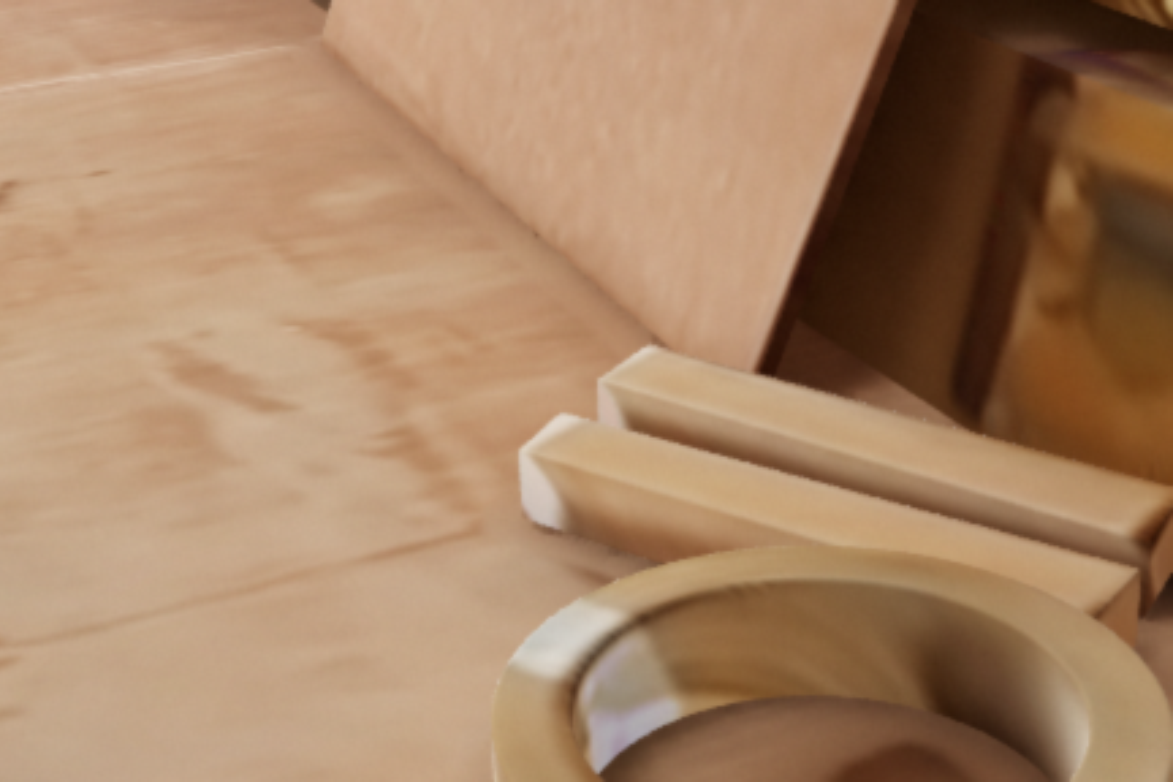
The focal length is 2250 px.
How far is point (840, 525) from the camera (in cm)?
41.2
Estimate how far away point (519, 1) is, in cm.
63.6
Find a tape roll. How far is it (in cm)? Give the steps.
Pixel: (783, 606)
Edge pixels: (508, 663), (1145, 663)
Apparent span = 1145 - 508 = 637 px
True span ≈ 10.0 cm
Depth = focal length * true span / apparent span = 2250 * 10.0 / 637 = 35.3 cm
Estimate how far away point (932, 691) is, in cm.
38.1
